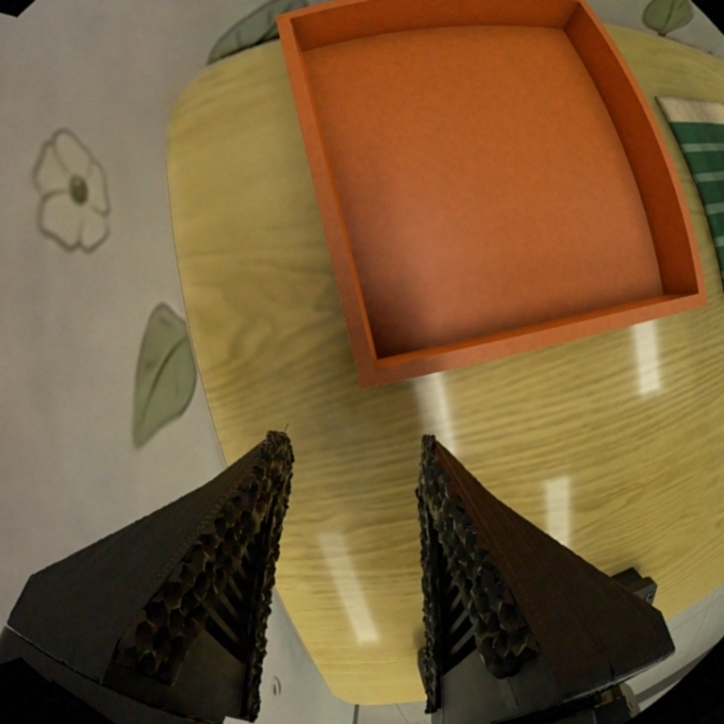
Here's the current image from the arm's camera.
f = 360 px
Q: How far into the scene is the box located at (x=563, y=214), counting from the camera?
A: 7 in.
Q: quick q: point (x=250, y=485) farther from cam than point (x=265, y=401)? (Y/N)
A: N.
Q: Point (x=360, y=572) is less than 5 in from camera, true? (Y/N)
A: N.
Q: So how far away from us is point (x=599, y=90) in this picture?
A: 6 in.
Q: What's the distance from my viewpoint to point (x=601, y=352)?
A: 7 in.
Q: Measure the box located at (x=563, y=214) to point (x=590, y=205), straight line.
A: 1 in.
